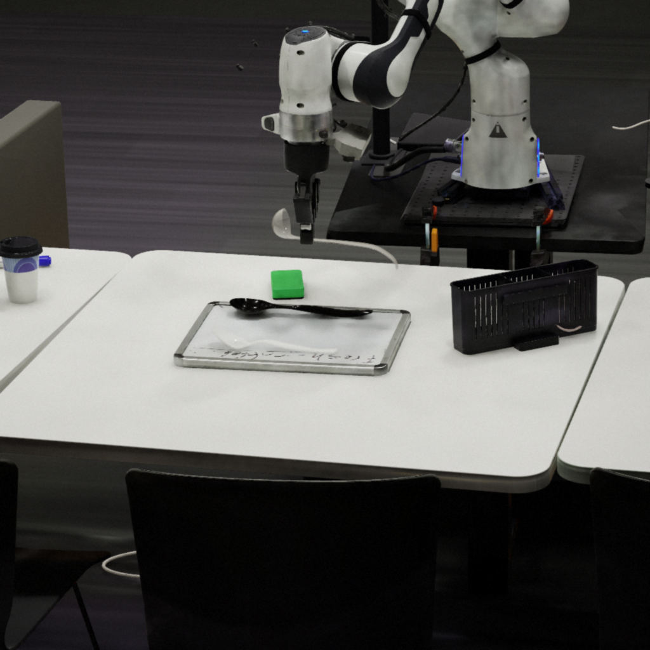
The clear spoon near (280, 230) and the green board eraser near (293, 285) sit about 1 ft from each other.
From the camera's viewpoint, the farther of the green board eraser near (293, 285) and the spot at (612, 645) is the green board eraser near (293, 285).
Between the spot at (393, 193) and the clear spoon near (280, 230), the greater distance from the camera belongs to the spot at (393, 193).
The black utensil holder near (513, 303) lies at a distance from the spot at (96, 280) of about 3 ft.
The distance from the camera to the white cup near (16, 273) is 15 ft.
